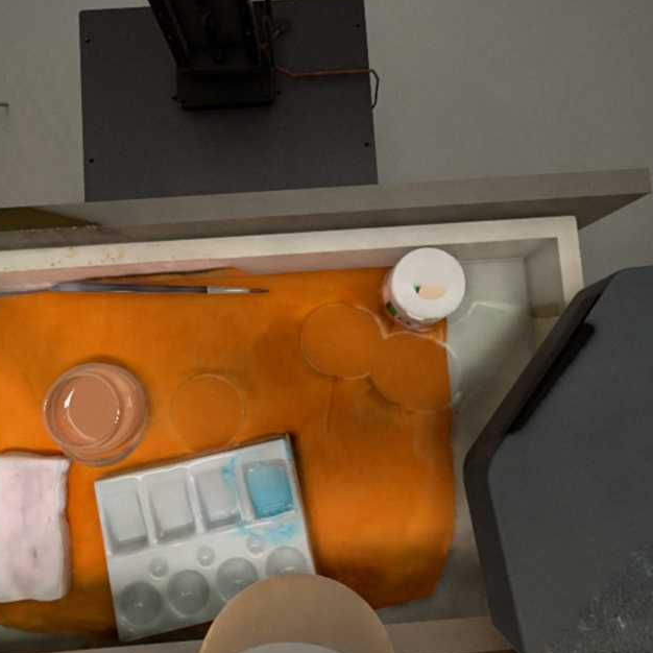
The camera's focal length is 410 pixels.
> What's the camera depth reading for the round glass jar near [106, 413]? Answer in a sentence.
From the lens, the round glass jar near [106, 413] is about 35 centimetres away.
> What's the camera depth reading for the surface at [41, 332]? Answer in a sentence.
From the lens, the surface at [41, 332] is about 36 centimetres away.
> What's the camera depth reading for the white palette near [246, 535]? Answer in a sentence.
From the lens, the white palette near [246, 535] is about 33 centimetres away.
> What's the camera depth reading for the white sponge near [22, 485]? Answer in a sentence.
From the lens, the white sponge near [22, 485] is about 34 centimetres away.
